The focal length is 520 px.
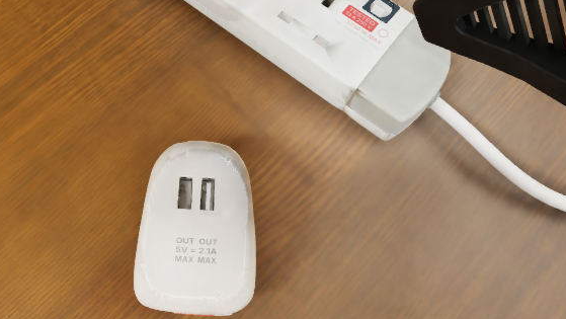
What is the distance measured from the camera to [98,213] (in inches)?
9.59

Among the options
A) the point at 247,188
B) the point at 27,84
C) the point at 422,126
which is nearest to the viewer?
the point at 247,188

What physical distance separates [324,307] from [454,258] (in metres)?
0.069

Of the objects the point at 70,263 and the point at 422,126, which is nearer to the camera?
the point at 70,263

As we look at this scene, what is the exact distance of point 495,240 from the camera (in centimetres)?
27.4

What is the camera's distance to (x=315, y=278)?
0.825ft

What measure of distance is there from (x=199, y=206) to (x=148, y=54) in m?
0.112

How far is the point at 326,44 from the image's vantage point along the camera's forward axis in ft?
0.884

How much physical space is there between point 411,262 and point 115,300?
0.140 metres

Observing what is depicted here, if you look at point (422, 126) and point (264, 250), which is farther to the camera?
point (422, 126)

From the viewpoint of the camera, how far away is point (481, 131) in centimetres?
29.4

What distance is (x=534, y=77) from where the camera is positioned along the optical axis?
156 mm

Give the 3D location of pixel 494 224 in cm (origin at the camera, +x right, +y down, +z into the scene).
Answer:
(10.3, 3.2, 27.7)

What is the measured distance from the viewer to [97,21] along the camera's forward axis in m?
0.279

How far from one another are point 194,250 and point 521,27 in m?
0.132

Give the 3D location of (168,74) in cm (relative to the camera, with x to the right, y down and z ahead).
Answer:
(-6.2, -4.6, 27.5)

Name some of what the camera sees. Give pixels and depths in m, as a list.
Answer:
- white charger plug (211, 195): 0.213 m

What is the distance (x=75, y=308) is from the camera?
0.747 feet
